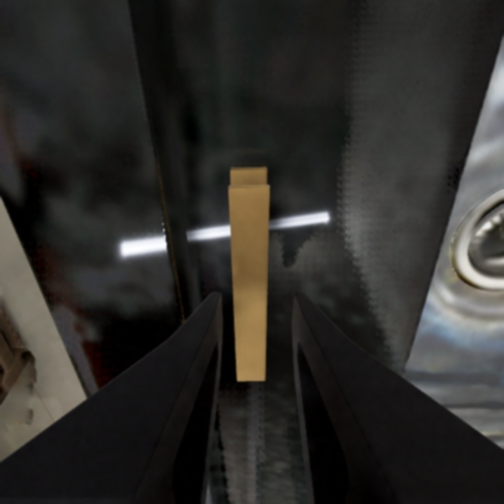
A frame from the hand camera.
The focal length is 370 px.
claw tip to the spot at pixel (418,1) distance:
9 cm.
fingertip proximity the spot at pixel (291,495) or the spot at pixel (382,173):
The spot at pixel (382,173).
